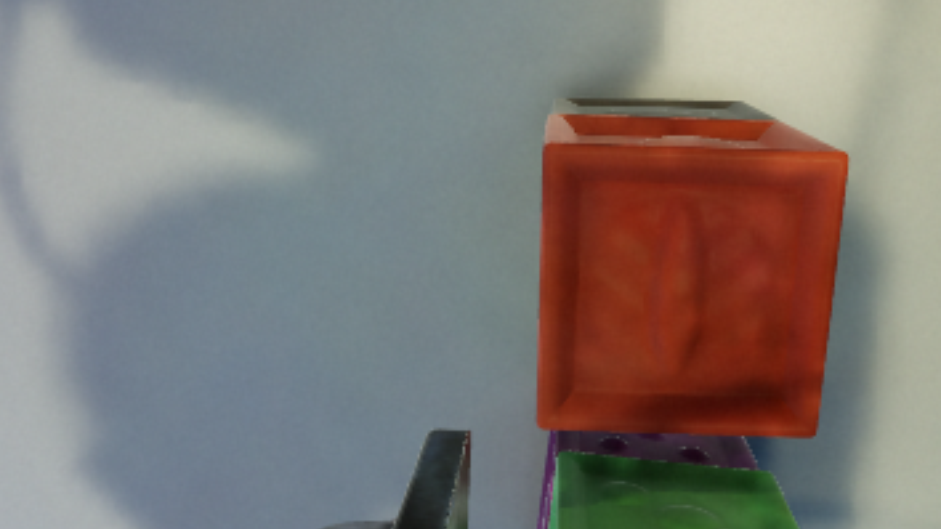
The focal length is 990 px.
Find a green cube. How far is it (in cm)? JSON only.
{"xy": [588, 514], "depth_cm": 21.8}
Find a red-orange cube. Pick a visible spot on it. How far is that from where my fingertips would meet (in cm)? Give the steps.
Where the fingertips would meet: at (725, 461), depth: about 17.1 cm
Red-orange cube: at (652, 229), depth: about 17.7 cm
Ahead = object depth - fingertip depth = 17.7 - 17.1 = 0.6 cm
Right of the fingertips: about -1.2 cm
Down from the fingertips: about -4.1 cm
Straight-line distance = sqrt(ahead^2 + right^2 + down^2) = sqrt(0.6^2 + (-1.2)^2 + (-4.1)^2) = 4.3 cm
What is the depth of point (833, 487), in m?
0.307
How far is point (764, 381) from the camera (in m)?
0.186
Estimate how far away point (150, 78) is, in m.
0.272
